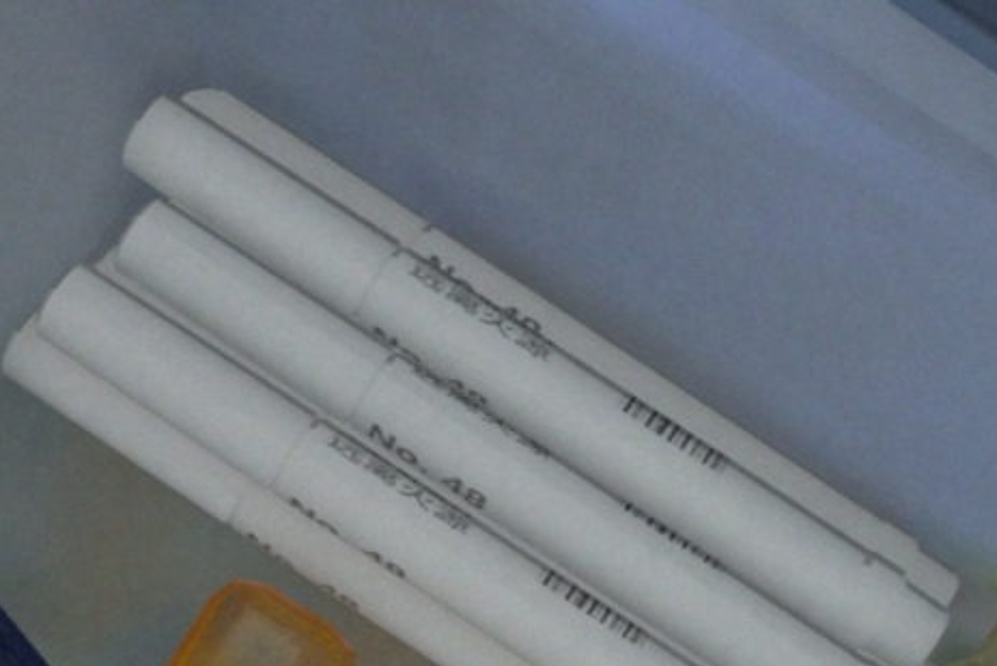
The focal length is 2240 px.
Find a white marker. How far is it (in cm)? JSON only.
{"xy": [619, 559], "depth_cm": 32.0}
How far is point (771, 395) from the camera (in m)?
0.32
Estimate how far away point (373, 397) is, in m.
0.32
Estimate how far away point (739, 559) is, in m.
0.32
